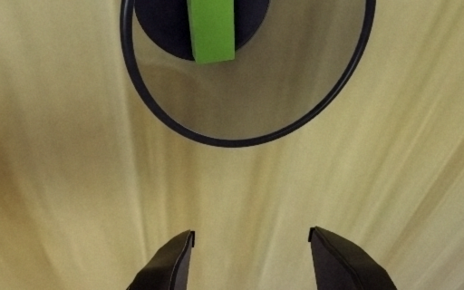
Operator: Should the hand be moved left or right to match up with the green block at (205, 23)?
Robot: left
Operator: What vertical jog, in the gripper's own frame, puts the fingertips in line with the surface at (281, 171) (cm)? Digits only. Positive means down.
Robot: 8.3
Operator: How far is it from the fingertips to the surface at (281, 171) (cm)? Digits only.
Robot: 19.9
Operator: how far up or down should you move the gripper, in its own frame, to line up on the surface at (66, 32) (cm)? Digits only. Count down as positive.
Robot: -4.6
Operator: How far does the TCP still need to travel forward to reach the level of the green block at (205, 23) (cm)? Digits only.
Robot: 11.0
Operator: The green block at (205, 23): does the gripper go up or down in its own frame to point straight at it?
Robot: up
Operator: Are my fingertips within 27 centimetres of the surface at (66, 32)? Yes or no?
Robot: Yes
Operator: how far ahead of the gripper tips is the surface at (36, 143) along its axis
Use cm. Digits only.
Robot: 11.1
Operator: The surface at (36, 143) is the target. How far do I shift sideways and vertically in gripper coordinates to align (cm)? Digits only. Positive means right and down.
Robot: -13.3, 2.3
